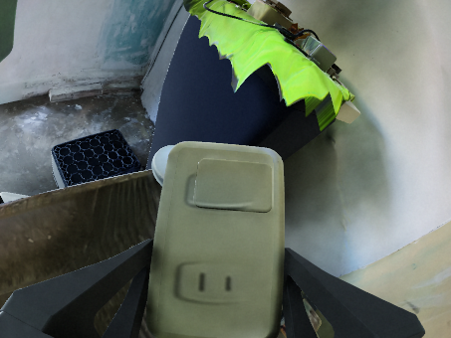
- How far to the side of the end effector does the neon green cloth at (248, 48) lie?
- right by 4.8cm
- Along the direction of approach, how far does the neon green cloth lie ahead of the tips?
- ~39.5cm
- From the wrist camera's point of view, how high or low is the neon green cloth relative to the gripper's aim?
- up by 18.2cm
